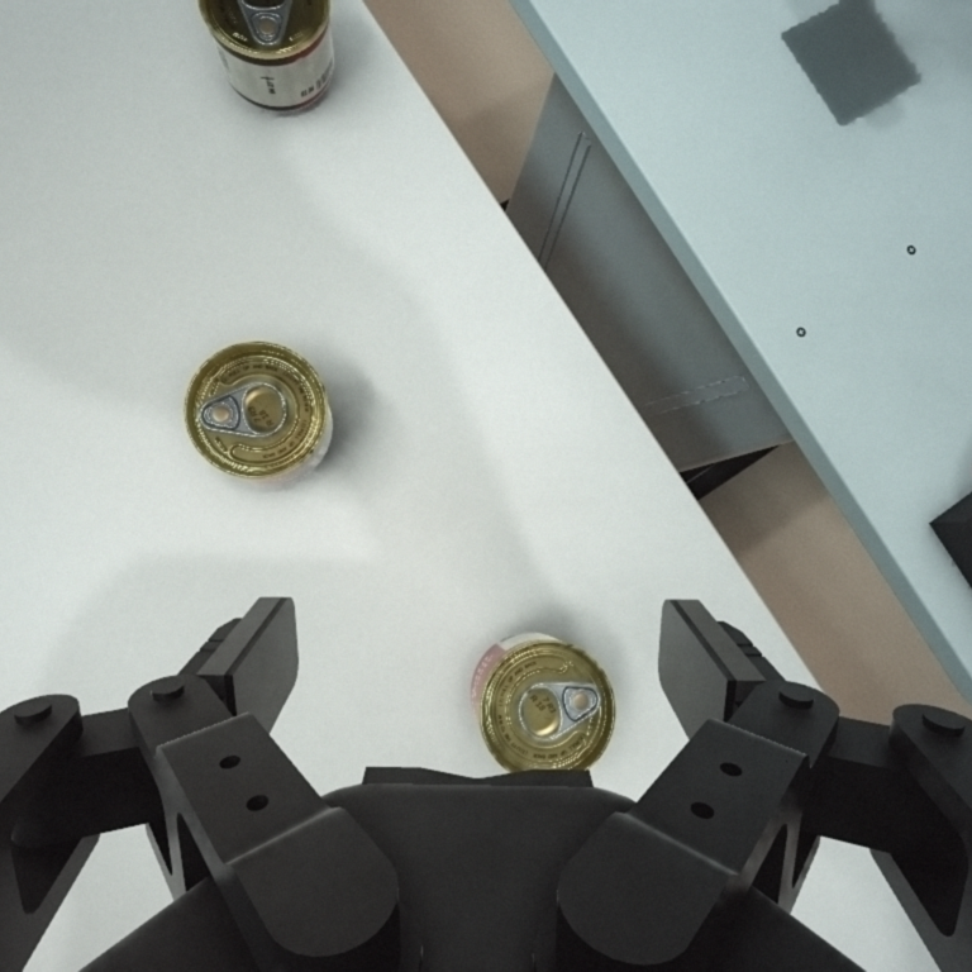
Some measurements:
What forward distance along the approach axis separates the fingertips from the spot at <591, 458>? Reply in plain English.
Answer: Only counting the approach direction, the spot at <591, 458> is forward of the fingertip plane by 14.5 centimeters.
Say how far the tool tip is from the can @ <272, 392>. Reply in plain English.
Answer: The separation between the fingertips and the can @ <272, 392> measures 13.6 centimeters.
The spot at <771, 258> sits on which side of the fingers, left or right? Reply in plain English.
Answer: Horizontally, the spot at <771, 258> is offset from the gripper to the right.
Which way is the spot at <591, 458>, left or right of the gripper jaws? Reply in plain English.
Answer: In this image, the spot at <591, 458> sits on the gripper's right.
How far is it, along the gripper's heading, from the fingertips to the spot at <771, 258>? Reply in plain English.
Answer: Ignoring sideways offset, the spot at <771, 258> is ahead of the fingertips along the gripper's pointing direction by 20.0 centimeters.
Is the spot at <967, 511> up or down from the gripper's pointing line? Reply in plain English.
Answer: To aim directly at the spot at <967, 511>, the end effector must shift, in its own frame, down.
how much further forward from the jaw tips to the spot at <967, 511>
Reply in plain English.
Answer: Projected onto the approach axis, the distance from the fingertips to the spot at <967, 511> comes to 15.3 centimeters.
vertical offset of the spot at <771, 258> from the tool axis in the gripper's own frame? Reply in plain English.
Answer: The up/down move of the end effector in its own frame that lines it up with the spot at <771, 258> is 10.6 centimeters up.
